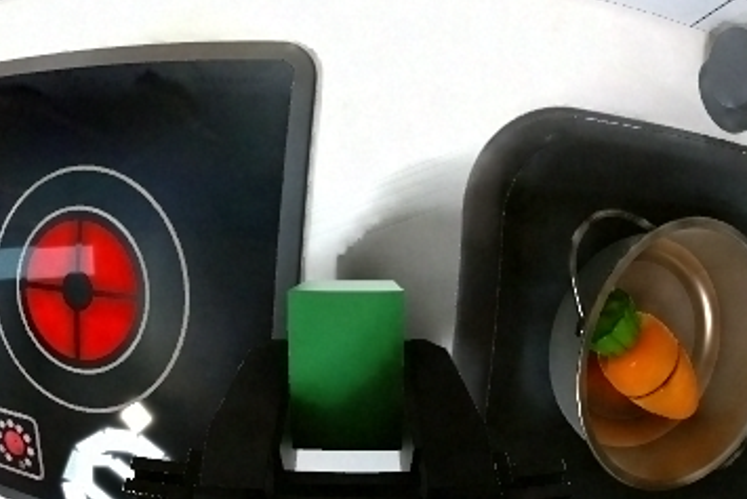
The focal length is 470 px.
max dimension of the green block at <358, 348>:
4cm
camera-to-pot distance:
21cm
